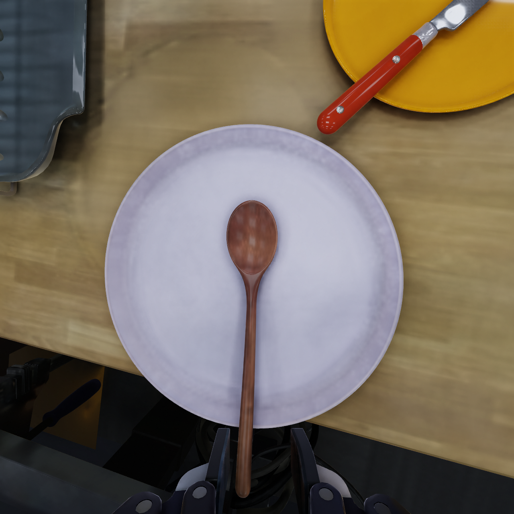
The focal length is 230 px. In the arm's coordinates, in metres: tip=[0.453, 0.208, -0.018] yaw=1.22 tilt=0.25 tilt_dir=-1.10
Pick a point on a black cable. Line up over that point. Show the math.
Black cable: at (235, 503)
Going straight down, the gripper lands at: (273, 375)
Gap right in the picture ~ -0.034 m
Gap up in the picture ~ -0.118 m
Picture right, in the arm's axes = (cos(yaw), sin(yaw)) = (cos(1.22), sin(1.22)) = (0.344, 0.939)
Picture up, in the arm's axes = (-sin(yaw), cos(yaw)) = (-0.939, 0.344)
Move = gap right * picture right + gap up * picture up = -0.034 * (0.344, 0.939) + (-0.118) * (-0.939, 0.344) = (0.099, -0.073) m
New position = tip + move = (0.453, 0.208) + (0.099, -0.073) = (0.552, 0.135) m
Length of the move = sqrt(0.099**2 + (-0.073)**2) = 0.123 m
Already lined up (within 0.02 m)? 0.123 >= 0.02, so no
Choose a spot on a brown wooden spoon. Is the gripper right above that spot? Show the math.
Brown wooden spoon: at (244, 224)
Going straight down, the gripper lands at: (273, 375)
Gap right in the picture ~ -0.025 m
Gap up in the picture ~ 0.132 m
Picture right, in the arm's axes = (cos(yaw), sin(yaw)) = (cos(1.22), sin(1.22)) = (0.344, 0.939)
Picture up, in the arm's axes = (-sin(yaw), cos(yaw)) = (-0.939, 0.344)
Move = gap right * picture right + gap up * picture up = -0.025 * (0.344, 0.939) + 0.132 * (-0.939, 0.344) = (-0.133, 0.022) m
New position = tip + move = (0.453, 0.208) + (-0.133, 0.022) = (0.320, 0.230) m
Length of the move = sqrt((-0.133)**2 + 0.022**2) = 0.135 m
Lined up (within 0.02 m)? 0.135 >= 0.02, so no
